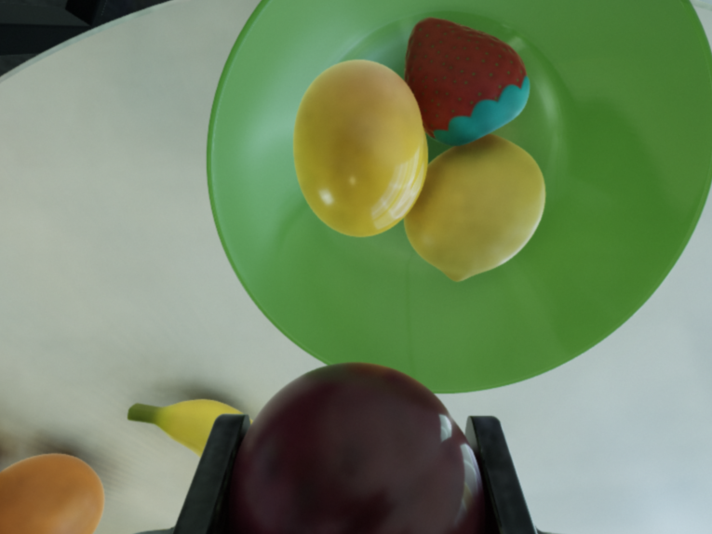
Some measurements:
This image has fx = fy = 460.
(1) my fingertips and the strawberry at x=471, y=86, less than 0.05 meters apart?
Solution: Nope
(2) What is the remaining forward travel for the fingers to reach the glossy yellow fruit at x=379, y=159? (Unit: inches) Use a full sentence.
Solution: Only counting the approach direction, the glossy yellow fruit at x=379, y=159 is forward of the fingertip plane by 3 inches.
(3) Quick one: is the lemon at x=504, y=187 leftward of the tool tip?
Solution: Nope
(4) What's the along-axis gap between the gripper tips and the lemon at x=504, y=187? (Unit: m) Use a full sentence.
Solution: The lemon at x=504, y=187 lies ahead of the gripper tips, along the gripper axis, by 0.09 meters.
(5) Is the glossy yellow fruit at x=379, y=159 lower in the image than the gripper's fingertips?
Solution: Nope.
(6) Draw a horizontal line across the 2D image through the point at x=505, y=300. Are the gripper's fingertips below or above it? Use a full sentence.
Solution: The gripper's fingertips appear below the point at x=505, y=300 in the 2D image.
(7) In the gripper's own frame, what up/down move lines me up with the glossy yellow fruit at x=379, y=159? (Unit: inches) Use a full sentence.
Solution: The up/down offset of the glossy yellow fruit at x=379, y=159 from the tool axis, in the gripper frame, is 2 inches up.
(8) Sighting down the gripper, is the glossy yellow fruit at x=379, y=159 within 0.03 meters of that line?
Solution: Nope
